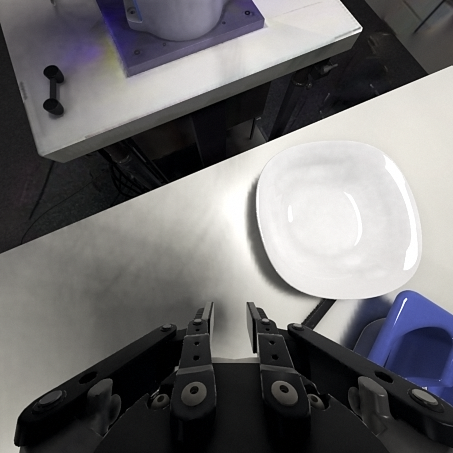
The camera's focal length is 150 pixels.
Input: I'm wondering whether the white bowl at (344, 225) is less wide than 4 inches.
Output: No.
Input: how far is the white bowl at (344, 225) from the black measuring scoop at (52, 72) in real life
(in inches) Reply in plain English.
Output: approx 20.8 inches
